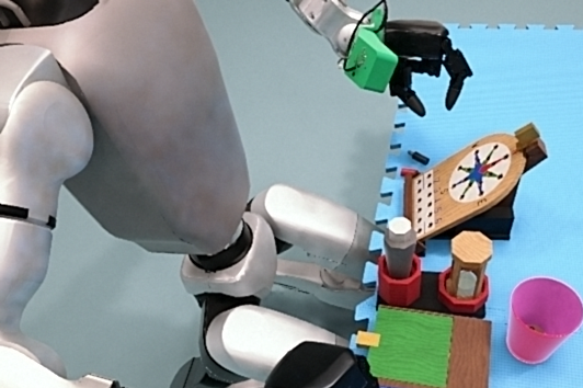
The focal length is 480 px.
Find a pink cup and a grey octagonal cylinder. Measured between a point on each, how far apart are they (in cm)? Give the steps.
Pink cup: at (567, 307), depth ≈ 53.1 cm
Grey octagonal cylinder: at (401, 236), depth ≈ 52.5 cm
Difference in the image plane ≈ 19.9 cm
Depth difference = 53.1 - 52.5 = 0.6 cm
Distance = sqrt(difference in the image plane^2 + depth difference^2) = sqrt(19.9^2 + 0.6^2) = 19.9 cm
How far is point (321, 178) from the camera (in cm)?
129.3
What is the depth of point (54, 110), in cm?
33.8
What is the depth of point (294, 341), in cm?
65.3
